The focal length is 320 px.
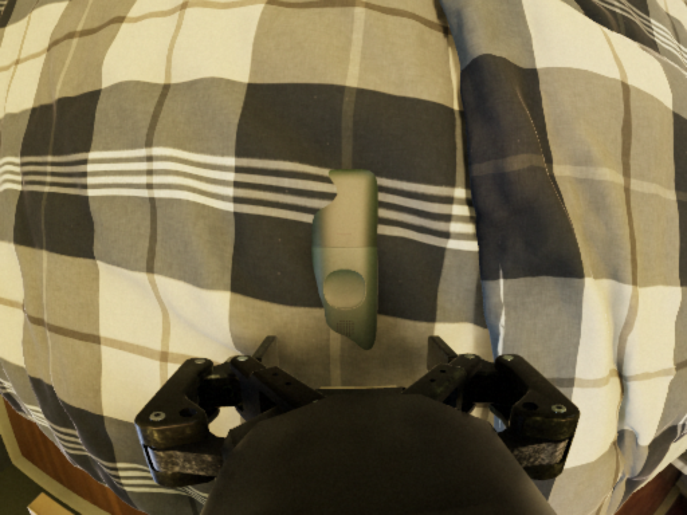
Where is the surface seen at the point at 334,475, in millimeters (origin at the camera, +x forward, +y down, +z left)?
(34, 28, 1)

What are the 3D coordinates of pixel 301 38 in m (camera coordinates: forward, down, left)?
(0.191, -0.158, 0.030)

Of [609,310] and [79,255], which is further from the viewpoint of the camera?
[79,255]

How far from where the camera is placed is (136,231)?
217mm

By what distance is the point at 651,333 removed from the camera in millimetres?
164

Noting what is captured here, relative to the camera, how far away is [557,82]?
0.163m

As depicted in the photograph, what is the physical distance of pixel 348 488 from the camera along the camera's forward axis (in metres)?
0.032

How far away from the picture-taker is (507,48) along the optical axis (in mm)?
172

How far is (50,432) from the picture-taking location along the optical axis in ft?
0.834

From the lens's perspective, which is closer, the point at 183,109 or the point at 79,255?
the point at 183,109

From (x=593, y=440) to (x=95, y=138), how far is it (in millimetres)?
486

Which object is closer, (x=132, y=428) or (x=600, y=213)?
(x=600, y=213)

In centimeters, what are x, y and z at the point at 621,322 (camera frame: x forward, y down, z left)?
(17.1, 4.9, -20.8)

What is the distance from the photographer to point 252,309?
20.7 cm

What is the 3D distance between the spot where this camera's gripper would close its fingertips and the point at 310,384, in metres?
0.048

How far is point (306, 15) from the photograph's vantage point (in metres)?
0.193

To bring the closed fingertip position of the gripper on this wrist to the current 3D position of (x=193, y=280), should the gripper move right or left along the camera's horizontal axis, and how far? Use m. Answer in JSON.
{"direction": "left", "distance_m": 0.111}

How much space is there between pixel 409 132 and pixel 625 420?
0.309 meters

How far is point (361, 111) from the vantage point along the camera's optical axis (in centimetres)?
19.6

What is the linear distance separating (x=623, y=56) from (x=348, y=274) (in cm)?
28.6

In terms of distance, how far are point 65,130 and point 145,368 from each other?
24.0cm

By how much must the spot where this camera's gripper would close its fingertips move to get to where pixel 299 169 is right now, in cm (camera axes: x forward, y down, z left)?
(1.9, -11.3, 3.5)

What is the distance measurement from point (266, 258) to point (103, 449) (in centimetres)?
27.9

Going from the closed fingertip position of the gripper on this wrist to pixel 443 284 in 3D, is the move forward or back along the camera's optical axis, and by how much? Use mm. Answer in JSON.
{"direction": "forward", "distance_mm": 40}

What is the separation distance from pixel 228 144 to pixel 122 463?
13.14 inches
